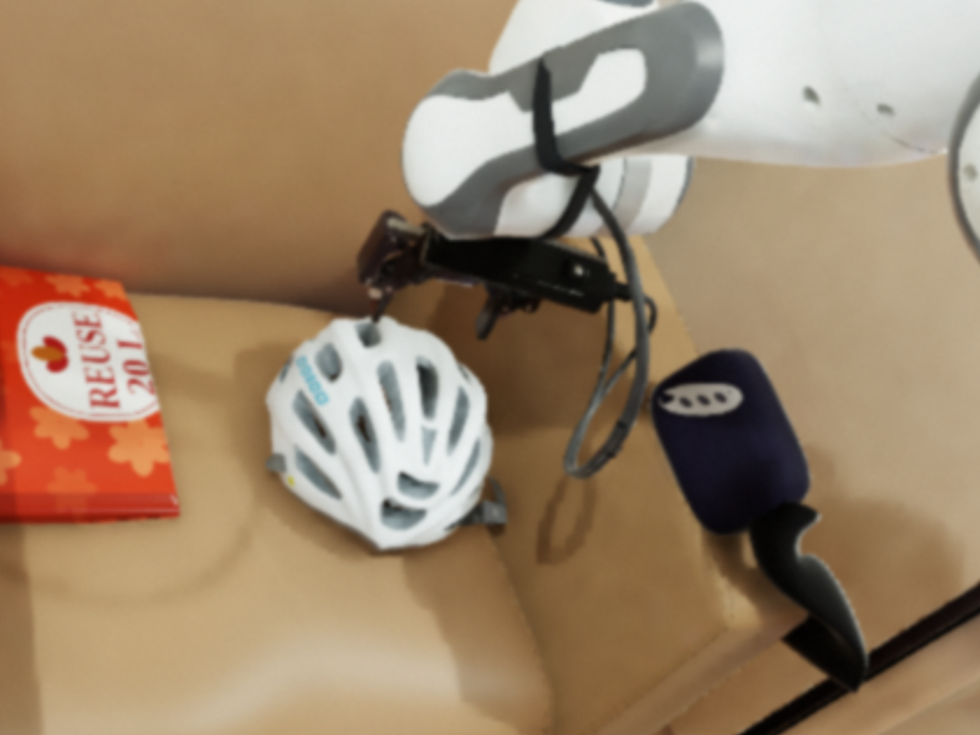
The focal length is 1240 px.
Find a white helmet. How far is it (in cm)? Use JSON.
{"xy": [422, 419], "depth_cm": 107.5}
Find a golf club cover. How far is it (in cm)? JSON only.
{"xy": [704, 401], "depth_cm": 100.1}
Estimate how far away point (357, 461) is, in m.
1.049
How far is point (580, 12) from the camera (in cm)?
75.6
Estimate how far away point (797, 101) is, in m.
0.543
